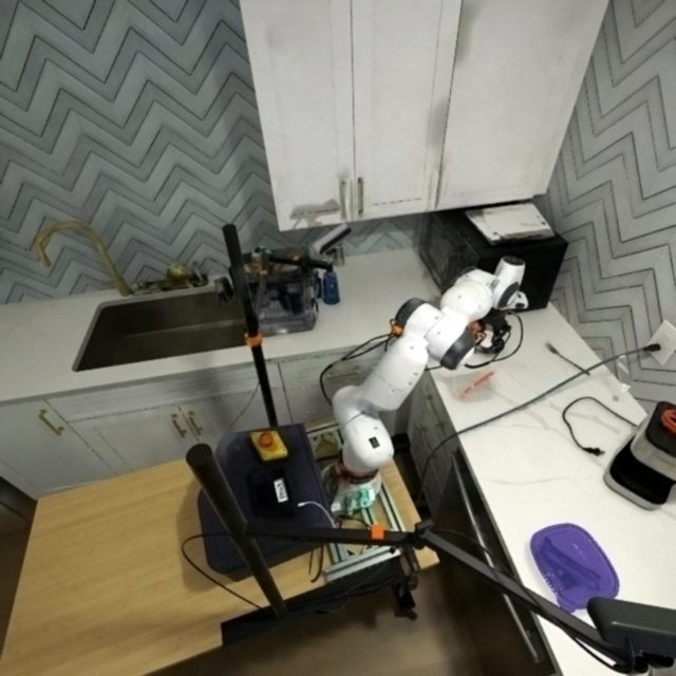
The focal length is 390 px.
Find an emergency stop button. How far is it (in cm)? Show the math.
Pixel: (269, 442)
Opposite edges: (262, 432), (278, 463)
Apparent size = √((278 − 262)² + (463 − 432)²) = 35 px
True size ≈ 11.1 cm
Distance from the camera = focal length × true size / apparent size = 390 × 11.1 / 35 = 123.7 cm
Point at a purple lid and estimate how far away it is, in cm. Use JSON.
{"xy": [556, 550], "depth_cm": 97.6}
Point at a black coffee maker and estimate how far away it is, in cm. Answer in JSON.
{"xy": [652, 475], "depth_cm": 110.1}
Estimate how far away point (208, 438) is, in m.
1.898
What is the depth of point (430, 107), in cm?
132.0
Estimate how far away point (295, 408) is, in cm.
184.3
